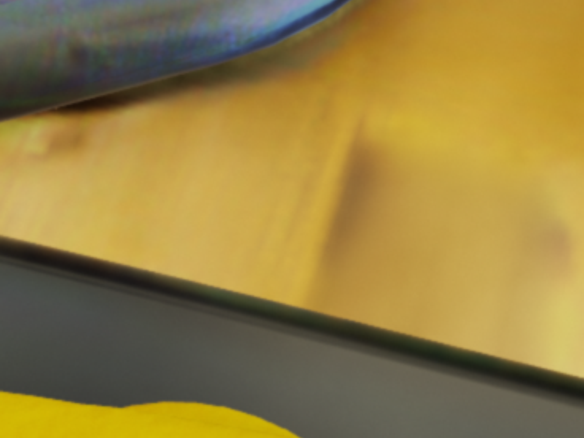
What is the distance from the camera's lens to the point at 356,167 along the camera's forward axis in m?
0.767

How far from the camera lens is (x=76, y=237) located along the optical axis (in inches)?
29.46

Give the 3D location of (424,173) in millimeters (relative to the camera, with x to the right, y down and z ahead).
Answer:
(64, -22, 764)

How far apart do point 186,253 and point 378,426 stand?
561 mm

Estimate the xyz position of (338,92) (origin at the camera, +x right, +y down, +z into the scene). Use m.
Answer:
(0.023, -0.064, 0.794)

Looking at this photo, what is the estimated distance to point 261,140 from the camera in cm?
77.8

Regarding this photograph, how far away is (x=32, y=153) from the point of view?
0.778m

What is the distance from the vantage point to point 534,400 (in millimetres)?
188

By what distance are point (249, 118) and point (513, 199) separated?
13.6 centimetres

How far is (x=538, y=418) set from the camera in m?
0.186

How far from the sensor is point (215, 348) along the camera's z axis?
0.619 feet

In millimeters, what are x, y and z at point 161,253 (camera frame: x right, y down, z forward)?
(-63, 16, 742)

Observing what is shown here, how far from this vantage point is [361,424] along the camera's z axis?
0.184m

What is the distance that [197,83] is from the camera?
2.624ft
